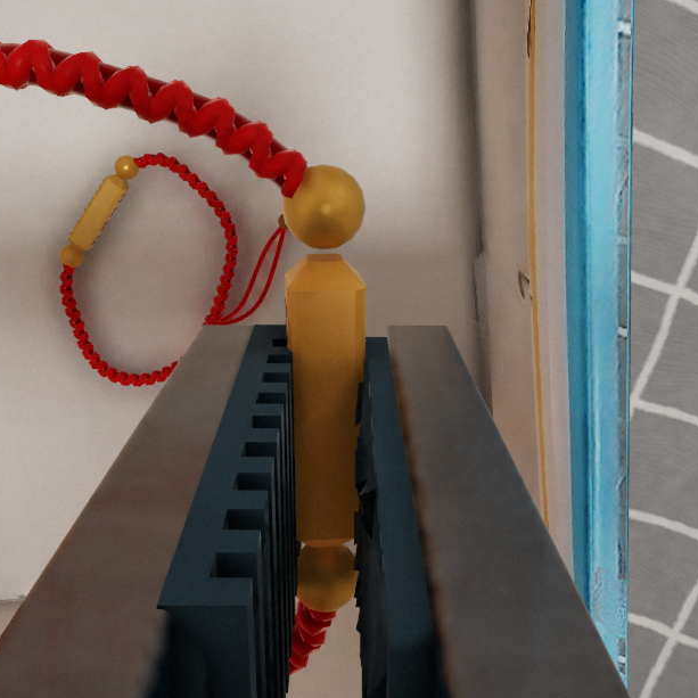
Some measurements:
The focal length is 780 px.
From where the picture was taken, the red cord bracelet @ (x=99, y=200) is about 22.4 cm away.
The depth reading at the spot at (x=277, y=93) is 22.1 cm.
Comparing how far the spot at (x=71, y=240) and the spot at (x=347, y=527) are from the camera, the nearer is the spot at (x=347, y=527).
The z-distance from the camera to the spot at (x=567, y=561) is 14.8 cm.
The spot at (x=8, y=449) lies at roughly 25.8 cm from the camera.
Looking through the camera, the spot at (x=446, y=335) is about 7.0 cm away.
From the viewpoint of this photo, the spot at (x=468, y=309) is 24.2 cm away.
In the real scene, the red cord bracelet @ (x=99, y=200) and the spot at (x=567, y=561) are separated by 16.0 cm, point to point.
